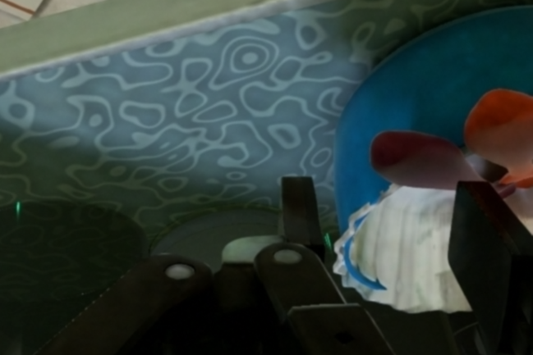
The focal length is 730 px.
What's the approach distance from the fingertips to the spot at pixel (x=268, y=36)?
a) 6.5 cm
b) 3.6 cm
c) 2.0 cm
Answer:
a)
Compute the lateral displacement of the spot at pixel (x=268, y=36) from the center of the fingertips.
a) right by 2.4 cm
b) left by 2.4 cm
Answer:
b)
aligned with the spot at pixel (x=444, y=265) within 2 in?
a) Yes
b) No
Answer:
b)
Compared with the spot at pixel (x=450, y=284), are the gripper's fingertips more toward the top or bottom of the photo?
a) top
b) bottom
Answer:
a)
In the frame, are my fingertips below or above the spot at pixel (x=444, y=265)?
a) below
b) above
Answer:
b)
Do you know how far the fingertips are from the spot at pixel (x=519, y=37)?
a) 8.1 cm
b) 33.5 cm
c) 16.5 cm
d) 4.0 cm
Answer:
a)
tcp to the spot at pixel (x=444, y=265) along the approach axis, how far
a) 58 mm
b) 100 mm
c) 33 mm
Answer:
b)
